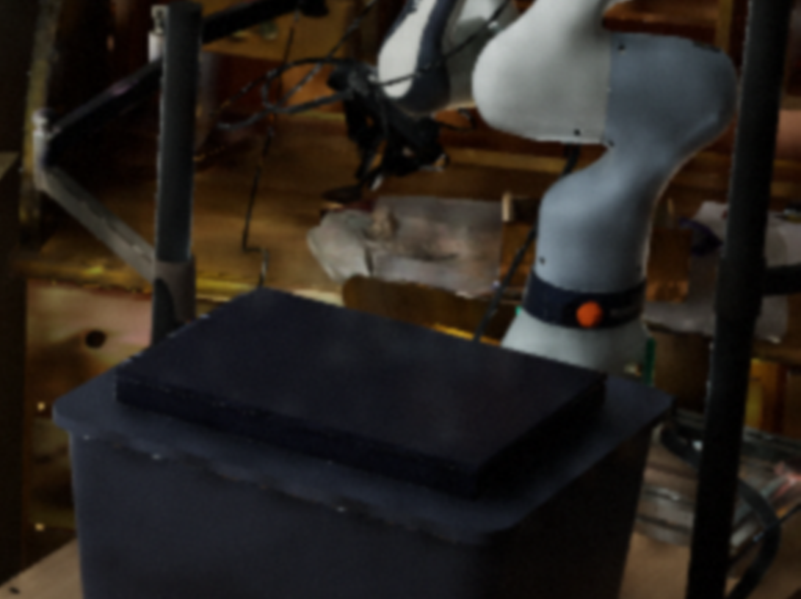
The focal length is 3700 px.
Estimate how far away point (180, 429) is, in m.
3.227
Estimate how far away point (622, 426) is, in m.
3.265
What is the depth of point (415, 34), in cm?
389.0
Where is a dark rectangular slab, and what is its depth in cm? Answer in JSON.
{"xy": [418, 434], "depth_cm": 314.7}
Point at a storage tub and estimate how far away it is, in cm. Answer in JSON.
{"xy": [310, 570], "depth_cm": 316.6}
